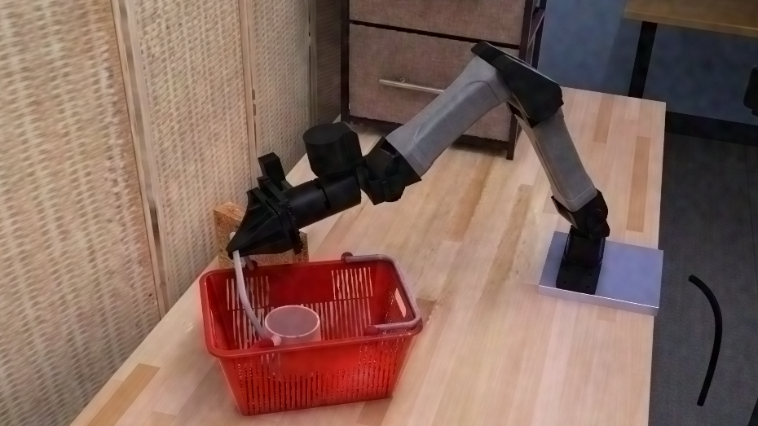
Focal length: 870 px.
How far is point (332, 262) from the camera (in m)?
1.280
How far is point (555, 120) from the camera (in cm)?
132.1
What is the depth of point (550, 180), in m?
1.428
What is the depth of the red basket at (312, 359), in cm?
113.6
